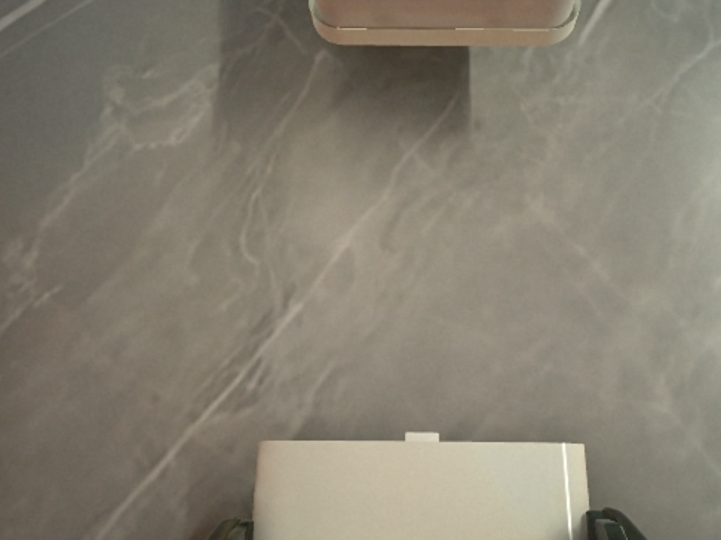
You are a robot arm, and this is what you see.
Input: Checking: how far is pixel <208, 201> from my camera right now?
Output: 14.9 cm, roughly.
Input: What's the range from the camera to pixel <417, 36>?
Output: About 12.4 cm.
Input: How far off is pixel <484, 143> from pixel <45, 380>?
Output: Roughly 11.3 cm in a straight line.
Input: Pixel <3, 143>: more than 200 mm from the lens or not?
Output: No.
